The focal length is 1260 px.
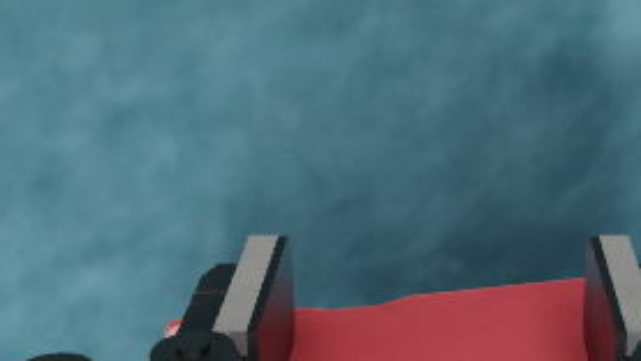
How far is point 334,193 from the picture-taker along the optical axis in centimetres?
28.5

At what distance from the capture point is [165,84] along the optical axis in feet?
0.890

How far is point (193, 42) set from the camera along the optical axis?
269 mm

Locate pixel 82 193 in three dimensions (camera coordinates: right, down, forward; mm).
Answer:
(-51, 3, 278)

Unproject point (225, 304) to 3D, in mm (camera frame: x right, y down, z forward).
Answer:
(-14, 19, 195)

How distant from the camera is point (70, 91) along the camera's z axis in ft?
0.884

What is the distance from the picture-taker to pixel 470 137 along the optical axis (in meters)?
0.285

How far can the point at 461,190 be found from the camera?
11.38 inches

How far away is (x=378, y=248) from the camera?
292 mm

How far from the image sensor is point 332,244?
0.950 ft

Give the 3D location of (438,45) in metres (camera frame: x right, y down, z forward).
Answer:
(0.026, -0.030, 0.276)

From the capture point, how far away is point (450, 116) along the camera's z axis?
0.926 ft
